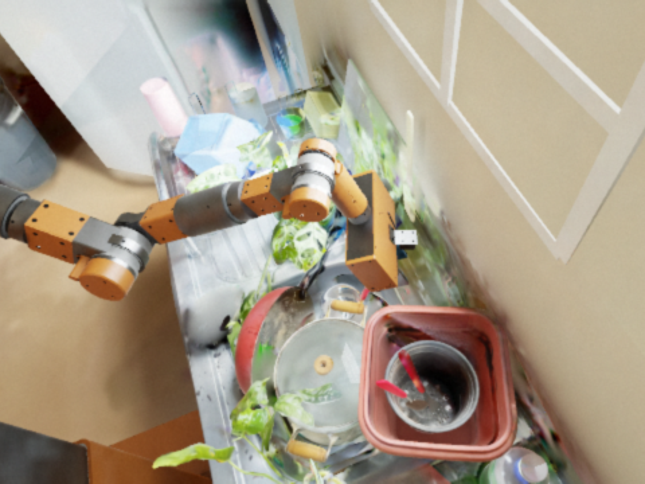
Of point x=360, y=127 and the pot at pixel x=294, y=448, the shallower in depth is the pot at pixel x=294, y=448.
Of the pink tumbler at pixel x=163, y=92 and the green leafy plant at pixel x=255, y=420, the shallower in depth is the green leafy plant.
Of point x=591, y=168 and point x=183, y=117, the shallower in depth is point x=591, y=168.
Of the pale yellow-green tub at pixel x=328, y=116 and point x=262, y=422, the shallower in depth is point x=262, y=422.
Of point x=16, y=41 and point x=595, y=86, the shallower in depth is point x=595, y=86.
distance from the pale yellow-green tub at pixel x=328, y=116 to the pink tumbler at pixel x=163, y=92 is roughly 406 millimetres
Point x=35, y=3 appears at a camera distance of 1692 millimetres.
